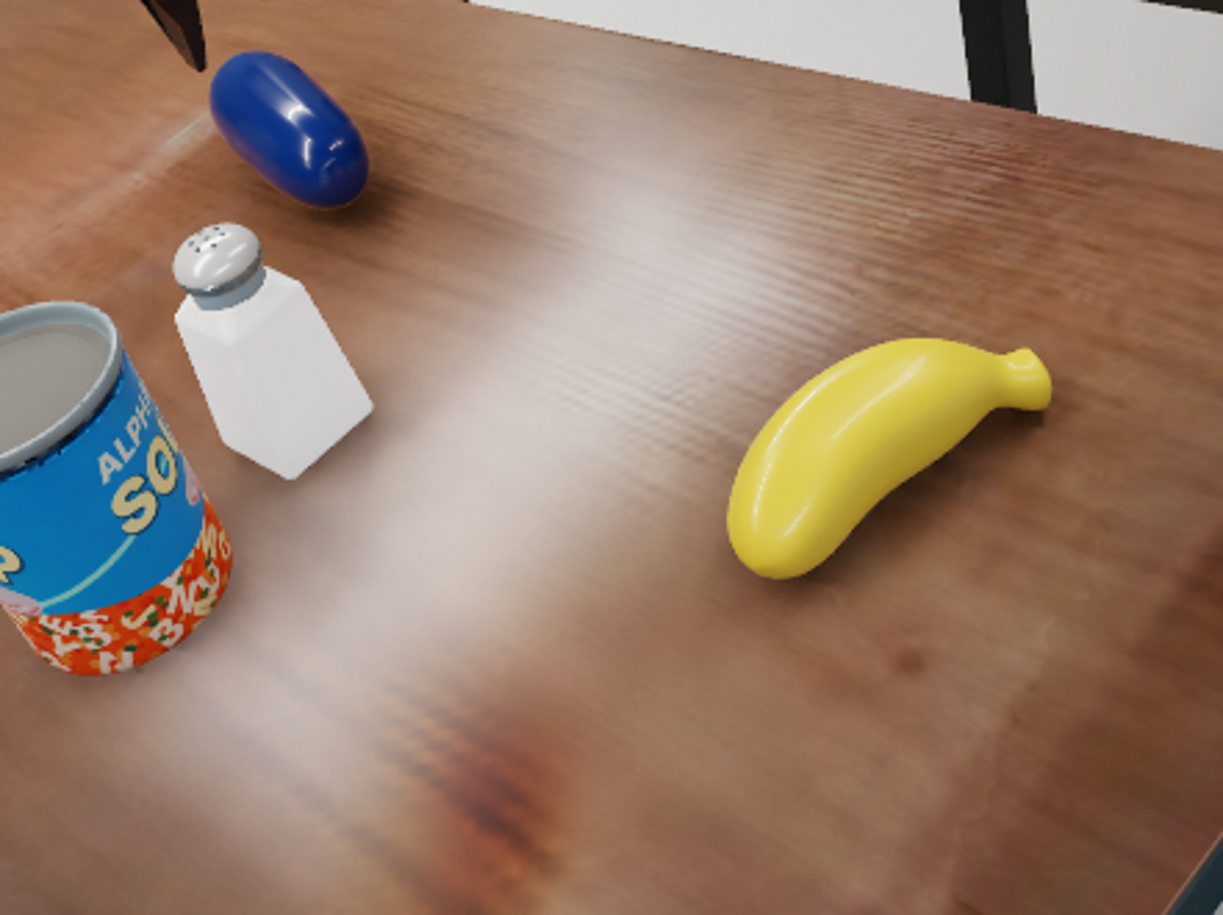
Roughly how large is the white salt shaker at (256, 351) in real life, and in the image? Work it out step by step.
True size ~ 7.8 cm
Opposite edges: (190, 238), (318, 456)
Size in the image = sqrt((318 - 190)**2 + (456 - 238)**2) = 253 px
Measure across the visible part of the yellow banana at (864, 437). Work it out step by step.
True size ~ 8.2 cm
Opposite edges: (729, 531), (988, 352)
Size in the image = sqrt((988 - 729)**2 + (531 - 352)**2) = 315 px
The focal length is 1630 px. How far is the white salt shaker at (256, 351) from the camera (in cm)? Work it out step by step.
Depth = focal length * true size / size in the image = 1630 * 7.8 / 253 = 50.3 cm
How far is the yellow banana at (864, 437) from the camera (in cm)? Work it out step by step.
Depth = focal length * true size / size in the image = 1630 * 8.2 / 315 = 42.4 cm
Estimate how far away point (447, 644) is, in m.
0.426
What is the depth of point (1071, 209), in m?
0.474
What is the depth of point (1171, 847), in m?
0.323
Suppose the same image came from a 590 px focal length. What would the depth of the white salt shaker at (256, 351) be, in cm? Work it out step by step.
Depth = focal length * true size / size in the image = 590 * 7.8 / 253 = 18.2 cm
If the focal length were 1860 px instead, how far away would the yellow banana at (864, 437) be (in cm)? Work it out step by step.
Depth = focal length * true size / size in the image = 1860 * 8.2 / 315 = 48.4 cm
